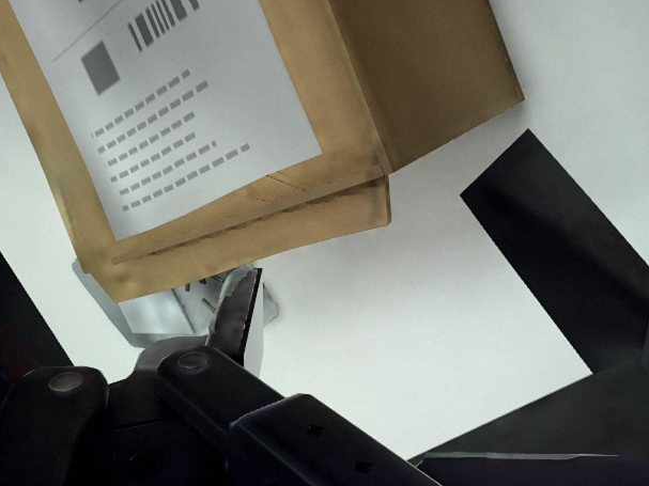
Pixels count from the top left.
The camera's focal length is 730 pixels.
Prompt: Estimate how far from the lens pixel [89, 417] is. Reply in plain English.
Response: Close to 4.0 inches.

Prompt: Pixel [165, 84] or pixel [59, 119]: which one is nearer the camera? Reply in plain English.
Response: The closer one is pixel [165, 84].

Prompt: Estimate the distance from the camera to pixel [326, 458]. Reply in plain English.
Response: 3.4 inches.

Prompt: Give me the range from the camera to pixel [645, 430]. Reply in plain English.
Response: It's 47.7 inches away.

Prompt: Please estimate how far pixel [566, 324] lies from pixel [645, 430]. Reply in plain English.
Response: They're about 39.0 inches apart.

Prompt: How far does the camera sit from pixel [528, 171]? Reply in plain English.
Response: Roughly 13.5 inches from the viewpoint.

Prompt: Find the distance between pixel [566, 324] and the camera. Reply in plain English.
Response: Pixel [566, 324] sits about 14.1 inches away.

